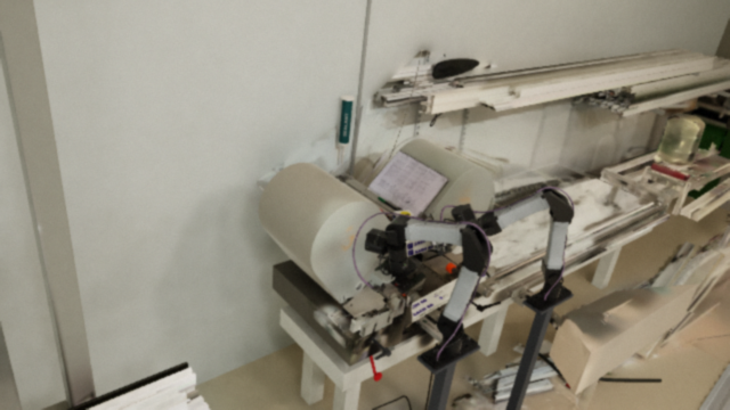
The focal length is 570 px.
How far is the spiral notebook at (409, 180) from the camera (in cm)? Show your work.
Physical size ≈ 21.5 cm
Edges: (393, 206), (422, 162)
Size in pixels = sqrt((422 - 393)^2 + (206 - 162)^2) = 53 px
Depth = focal length * physical size / size in pixels = 570 * 21.5 / 53 = 231.2 cm
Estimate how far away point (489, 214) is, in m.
2.015
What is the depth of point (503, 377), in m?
3.022
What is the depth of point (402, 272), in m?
1.795
